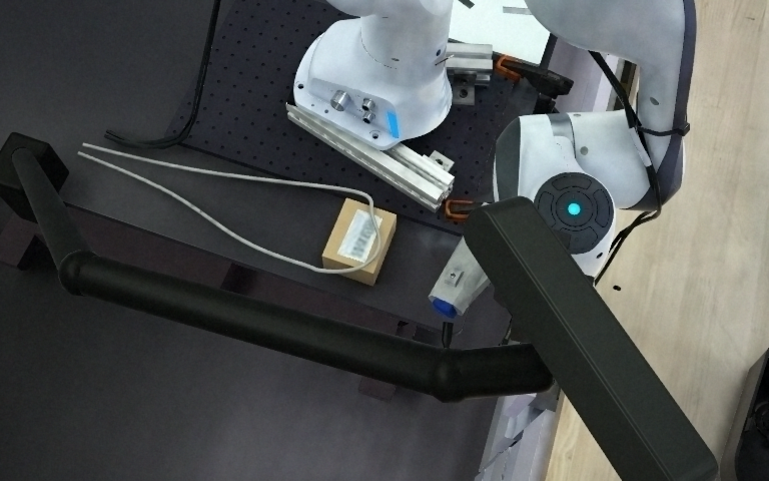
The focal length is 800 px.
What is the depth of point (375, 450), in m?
1.723
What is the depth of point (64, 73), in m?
1.228
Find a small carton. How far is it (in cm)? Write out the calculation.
Pixel: (353, 218)
Endpoints: (332, 231), (375, 249)
Size in pixels = √((375 − 332)² + (249 − 231)²) = 47 px
Physical size ≈ 6.3 cm
Depth = focal length × physical size ÷ size in pixels = 800 × 6.3 ÷ 47 = 107.2 cm
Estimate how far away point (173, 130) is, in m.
1.178
